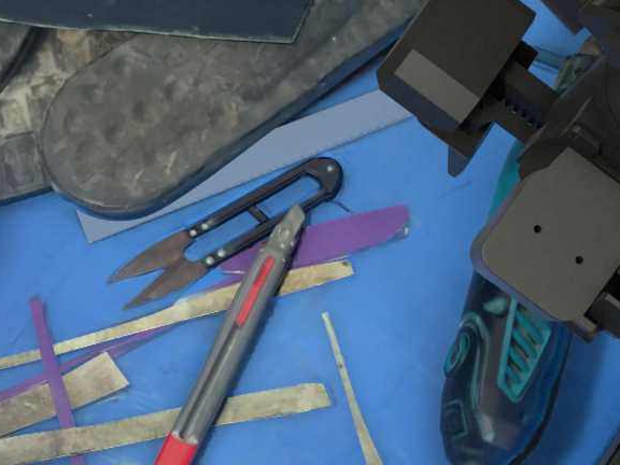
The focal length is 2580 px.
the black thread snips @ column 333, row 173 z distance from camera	1.19 m.
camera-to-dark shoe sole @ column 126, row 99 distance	1.18 m.
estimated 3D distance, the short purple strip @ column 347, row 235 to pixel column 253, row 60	0.09 m.
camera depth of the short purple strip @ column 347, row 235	1.19 m.
